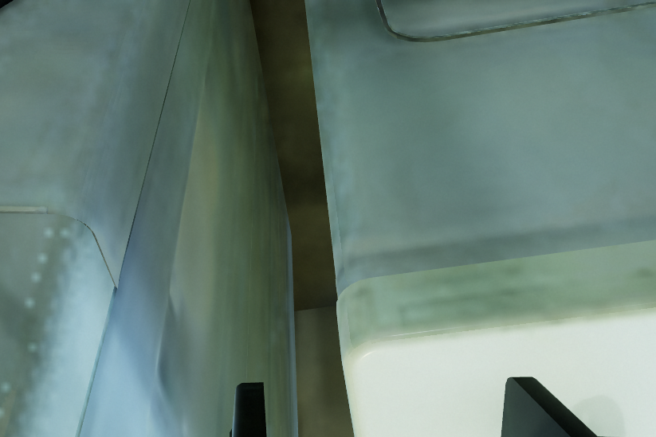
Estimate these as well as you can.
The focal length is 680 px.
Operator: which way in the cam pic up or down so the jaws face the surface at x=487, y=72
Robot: up
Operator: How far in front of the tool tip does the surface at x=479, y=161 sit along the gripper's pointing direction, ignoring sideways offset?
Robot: 11.0 cm
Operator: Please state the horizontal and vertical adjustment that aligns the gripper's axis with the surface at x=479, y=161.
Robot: 5.8 cm to the right, then 5.1 cm up
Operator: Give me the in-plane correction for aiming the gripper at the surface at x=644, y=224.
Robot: 9.9 cm to the right, then 3.4 cm up
